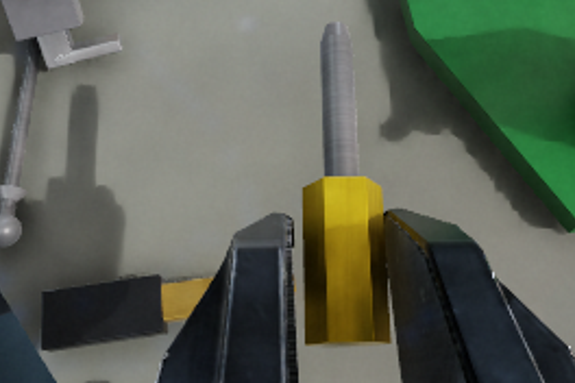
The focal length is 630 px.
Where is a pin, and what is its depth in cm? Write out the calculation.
Pixel: (340, 203)
Edge pixels: (305, 185), (376, 183)
Size in pixels = √((376 - 305)² + (185 - 183)²) = 71 px
Real size ≈ 1.2 cm
Depth = focal length · real size / size in pixels = 630 · 1.2 / 71 = 10.6 cm
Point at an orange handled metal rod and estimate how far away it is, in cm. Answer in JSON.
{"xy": [11, 227], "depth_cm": 16.9}
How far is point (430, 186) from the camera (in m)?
0.178
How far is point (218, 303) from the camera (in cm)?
7.8
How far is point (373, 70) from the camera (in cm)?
19.2
